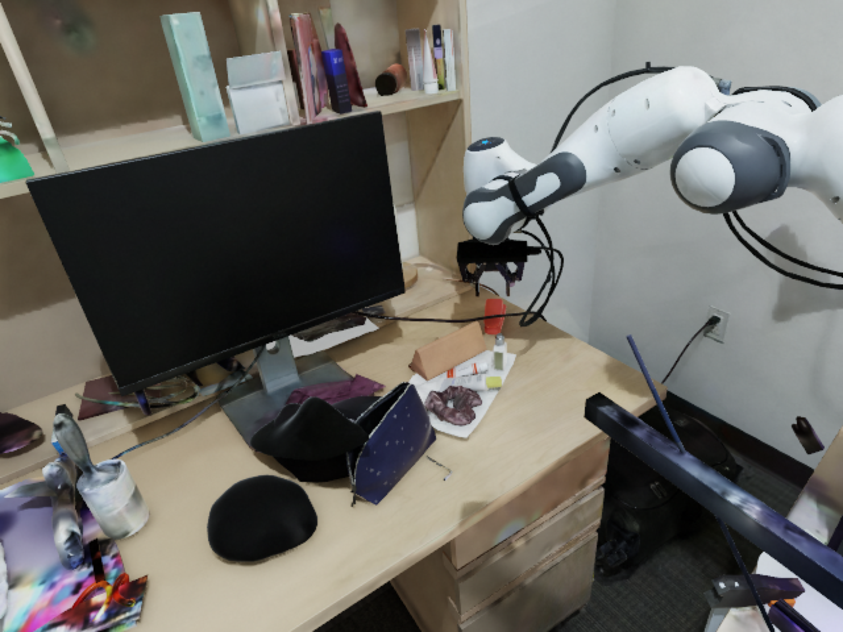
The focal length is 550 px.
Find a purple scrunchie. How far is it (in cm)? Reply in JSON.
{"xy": [455, 414], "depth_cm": 99.3}
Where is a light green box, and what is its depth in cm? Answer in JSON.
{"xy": [195, 53], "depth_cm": 89.7}
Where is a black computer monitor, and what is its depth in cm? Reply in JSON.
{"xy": [246, 208], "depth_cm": 87.9}
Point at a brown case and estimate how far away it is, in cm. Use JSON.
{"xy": [473, 341], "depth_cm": 116.9}
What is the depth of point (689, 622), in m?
1.415
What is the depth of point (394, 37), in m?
1.316
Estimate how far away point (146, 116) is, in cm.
106.8
